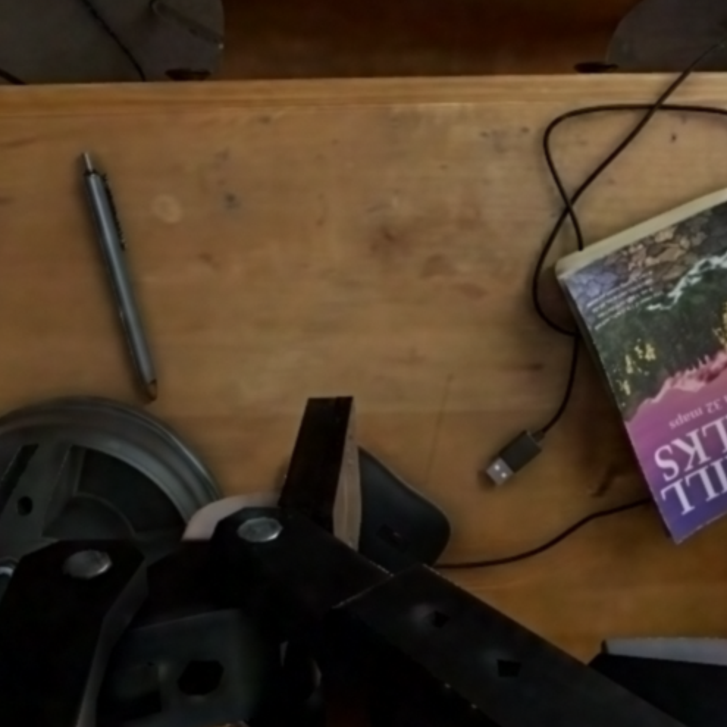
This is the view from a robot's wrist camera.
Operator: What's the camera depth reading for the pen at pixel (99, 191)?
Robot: 21.4 inches
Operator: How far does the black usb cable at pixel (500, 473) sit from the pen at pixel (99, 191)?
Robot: 10.9 inches
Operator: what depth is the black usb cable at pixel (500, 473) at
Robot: 22.8 inches
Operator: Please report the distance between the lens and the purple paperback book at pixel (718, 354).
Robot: 21.6 inches
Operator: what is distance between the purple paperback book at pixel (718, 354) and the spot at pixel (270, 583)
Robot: 19.4 inches
